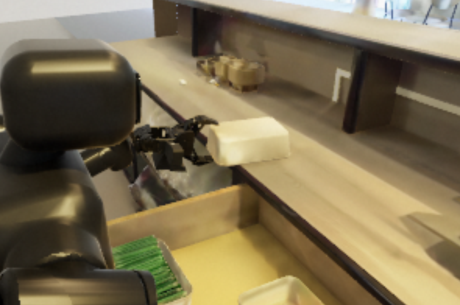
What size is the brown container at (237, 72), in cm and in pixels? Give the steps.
Physical size ≈ 17.7 cm
Opposite edges: (222, 76), (265, 76)
Size in the image = 265 − 222 = 43 px
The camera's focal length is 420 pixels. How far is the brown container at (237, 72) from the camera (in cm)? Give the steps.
Depth = focal length × physical size ÷ size in the image = 420 × 17.7 ÷ 43 = 172.9 cm
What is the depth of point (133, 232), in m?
1.057
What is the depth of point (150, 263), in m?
0.988
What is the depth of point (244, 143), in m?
1.132
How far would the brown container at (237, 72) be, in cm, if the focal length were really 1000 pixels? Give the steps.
Depth = focal length × physical size ÷ size in the image = 1000 × 17.7 ÷ 43 = 411.6 cm
